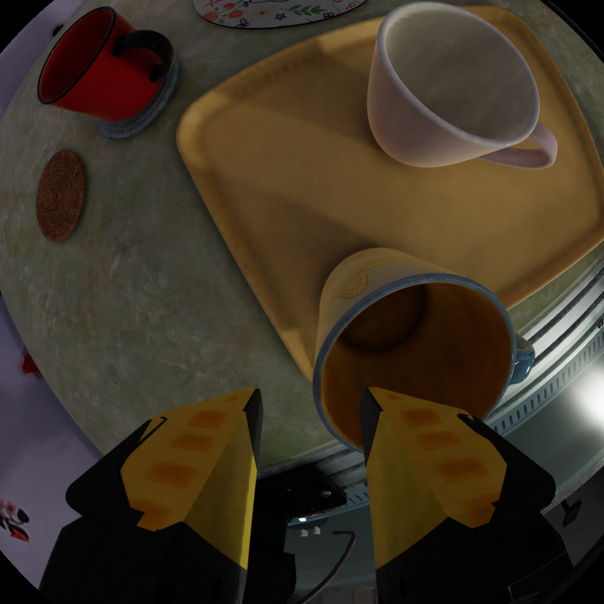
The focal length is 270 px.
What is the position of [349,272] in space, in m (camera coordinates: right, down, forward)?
(0.024, -0.015, 0.135)

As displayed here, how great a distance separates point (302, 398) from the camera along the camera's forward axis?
0.770 ft

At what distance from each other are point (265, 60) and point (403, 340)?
0.24 meters

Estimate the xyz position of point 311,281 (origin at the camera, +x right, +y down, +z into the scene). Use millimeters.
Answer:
(7, -15, 201)

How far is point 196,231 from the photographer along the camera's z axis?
7.96 inches

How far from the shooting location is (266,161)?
180 millimetres

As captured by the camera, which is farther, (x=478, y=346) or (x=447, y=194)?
(x=447, y=194)

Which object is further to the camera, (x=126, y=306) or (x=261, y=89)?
(x=126, y=306)

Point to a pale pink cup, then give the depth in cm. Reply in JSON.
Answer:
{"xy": [460, 98], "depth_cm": 11.8}

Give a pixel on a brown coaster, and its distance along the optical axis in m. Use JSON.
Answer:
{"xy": [52, 189], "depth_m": 0.194}

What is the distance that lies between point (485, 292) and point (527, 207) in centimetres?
17.5

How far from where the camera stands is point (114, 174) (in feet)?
0.63

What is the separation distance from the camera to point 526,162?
0.11m

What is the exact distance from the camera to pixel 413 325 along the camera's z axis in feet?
0.65

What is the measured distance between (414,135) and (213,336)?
21.0 cm

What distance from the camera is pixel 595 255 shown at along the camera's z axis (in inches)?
6.54

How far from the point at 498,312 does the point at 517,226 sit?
0.517ft

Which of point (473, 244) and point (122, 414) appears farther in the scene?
point (122, 414)

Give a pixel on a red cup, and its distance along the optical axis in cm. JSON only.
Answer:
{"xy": [112, 79], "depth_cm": 11.0}

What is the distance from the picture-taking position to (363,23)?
126mm
